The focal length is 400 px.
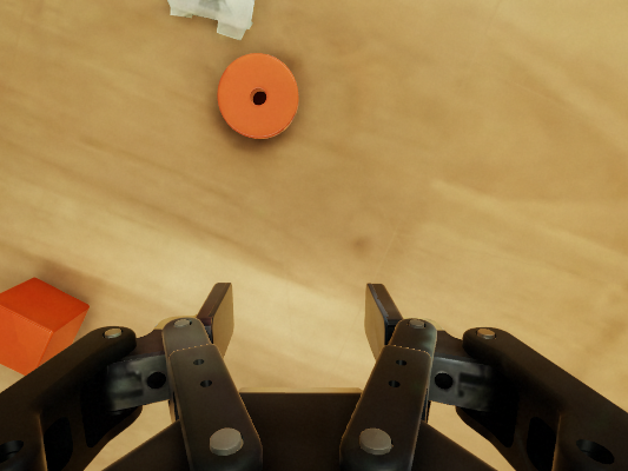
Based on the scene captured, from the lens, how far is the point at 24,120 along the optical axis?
0.19 metres

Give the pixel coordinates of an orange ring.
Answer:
(265, 68)

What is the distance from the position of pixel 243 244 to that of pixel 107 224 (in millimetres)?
70

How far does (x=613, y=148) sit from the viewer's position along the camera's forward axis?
20.0 cm

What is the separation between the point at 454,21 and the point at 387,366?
0.17 m

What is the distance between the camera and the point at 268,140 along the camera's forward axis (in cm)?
19.5

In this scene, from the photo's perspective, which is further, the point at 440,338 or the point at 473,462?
the point at 440,338

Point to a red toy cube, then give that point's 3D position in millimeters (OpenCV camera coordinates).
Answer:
(50,312), at (-127, 37, 188)

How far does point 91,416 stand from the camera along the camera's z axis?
0.365 ft

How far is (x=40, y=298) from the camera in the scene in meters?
0.19

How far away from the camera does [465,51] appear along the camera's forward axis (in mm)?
189

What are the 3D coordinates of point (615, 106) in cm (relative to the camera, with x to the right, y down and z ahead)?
(14.2, -6.1, 19.5)

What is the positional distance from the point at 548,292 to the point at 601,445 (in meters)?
0.16

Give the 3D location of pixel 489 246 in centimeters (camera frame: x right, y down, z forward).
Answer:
(8.9, 0.6, 20.9)

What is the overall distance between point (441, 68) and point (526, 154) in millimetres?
59

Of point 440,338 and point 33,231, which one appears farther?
point 33,231

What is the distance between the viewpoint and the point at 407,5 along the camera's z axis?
0.18 meters

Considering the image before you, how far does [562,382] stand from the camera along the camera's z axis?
94 millimetres

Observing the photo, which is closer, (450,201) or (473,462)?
(473,462)
